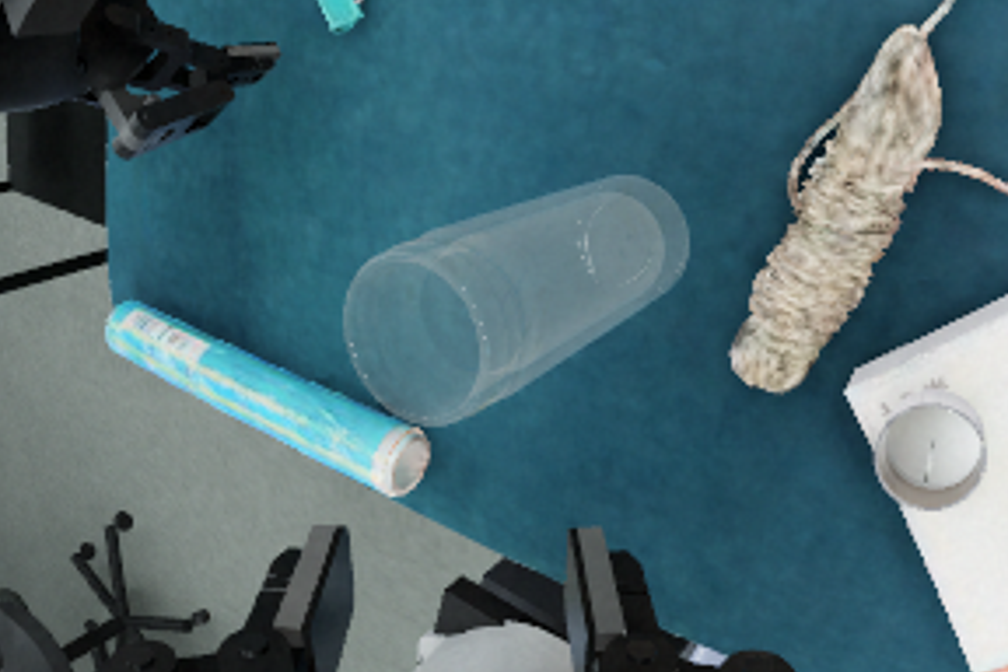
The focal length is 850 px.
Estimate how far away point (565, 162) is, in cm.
44.2
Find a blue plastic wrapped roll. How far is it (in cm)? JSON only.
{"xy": [302, 425], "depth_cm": 53.9}
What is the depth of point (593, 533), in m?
0.164
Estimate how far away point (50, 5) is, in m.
0.240
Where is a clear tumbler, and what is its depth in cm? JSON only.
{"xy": [484, 323], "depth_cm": 26.6}
